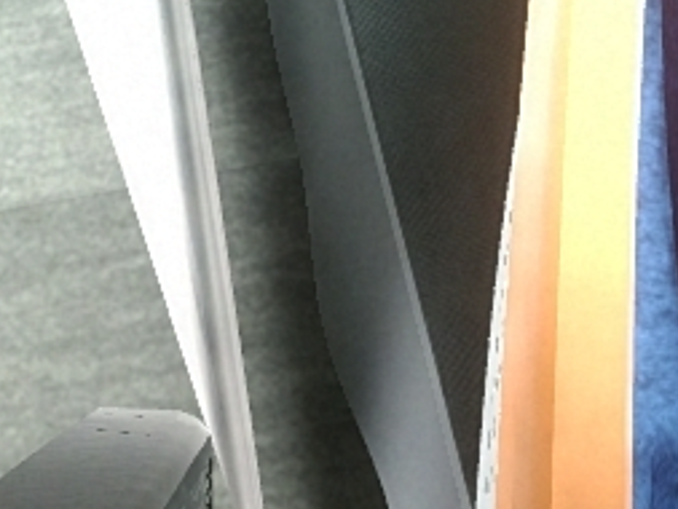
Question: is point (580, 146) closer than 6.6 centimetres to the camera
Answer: no

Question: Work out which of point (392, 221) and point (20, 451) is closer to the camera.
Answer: point (392, 221)

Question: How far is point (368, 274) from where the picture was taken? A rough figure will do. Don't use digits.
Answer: thirty-seven centimetres

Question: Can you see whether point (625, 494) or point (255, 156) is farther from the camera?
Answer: point (255, 156)

